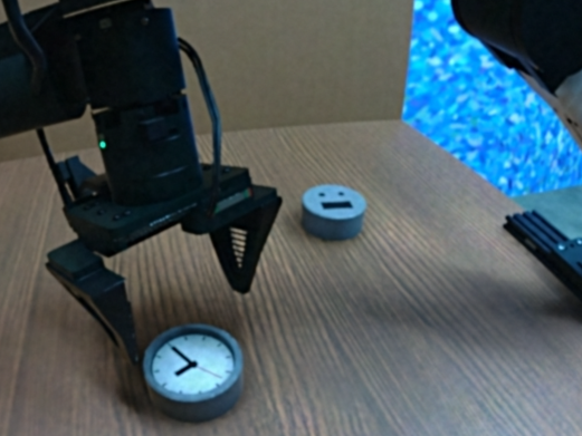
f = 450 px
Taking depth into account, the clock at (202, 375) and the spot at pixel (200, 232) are one hundred twenty-four millimetres apart.
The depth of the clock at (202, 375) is three hundred thirteen millimetres.
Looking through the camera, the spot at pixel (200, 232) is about two hundred fifty-four millimetres away.
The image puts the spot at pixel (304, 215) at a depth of five hundred nineteen millimetres.
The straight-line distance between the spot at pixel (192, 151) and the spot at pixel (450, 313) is three hundred four millimetres.
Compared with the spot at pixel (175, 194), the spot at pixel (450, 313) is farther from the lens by one hundred seventy-seven millimetres.
